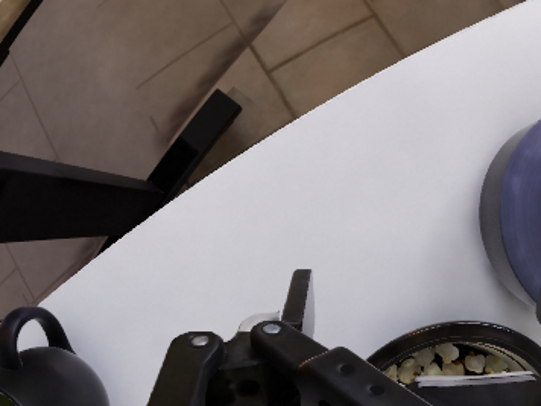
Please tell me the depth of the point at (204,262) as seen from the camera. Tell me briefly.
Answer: I'd estimate 13.1 inches.
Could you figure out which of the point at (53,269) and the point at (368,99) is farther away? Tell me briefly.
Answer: The point at (53,269) lies farther out.
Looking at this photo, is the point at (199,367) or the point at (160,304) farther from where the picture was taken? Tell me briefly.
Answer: The point at (160,304) is the more distant one.
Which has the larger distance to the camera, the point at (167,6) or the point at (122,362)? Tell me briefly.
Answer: The point at (167,6), it's more distant.
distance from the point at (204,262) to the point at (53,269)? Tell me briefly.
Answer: approx 40.9 inches
